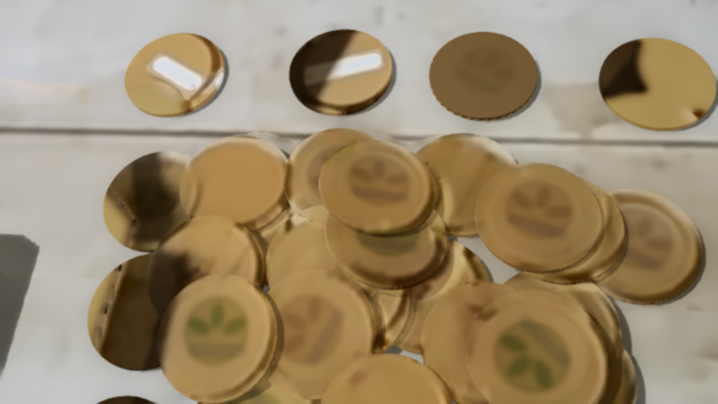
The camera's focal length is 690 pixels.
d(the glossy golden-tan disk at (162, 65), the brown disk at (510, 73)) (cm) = 18.7
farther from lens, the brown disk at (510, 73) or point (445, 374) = brown disk at (510, 73)
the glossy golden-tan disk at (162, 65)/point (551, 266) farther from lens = glossy golden-tan disk at (162, 65)
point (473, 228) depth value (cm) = 31.7
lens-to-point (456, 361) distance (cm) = 28.2
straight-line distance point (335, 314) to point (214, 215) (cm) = 7.8
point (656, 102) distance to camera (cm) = 33.7
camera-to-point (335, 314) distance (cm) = 29.6
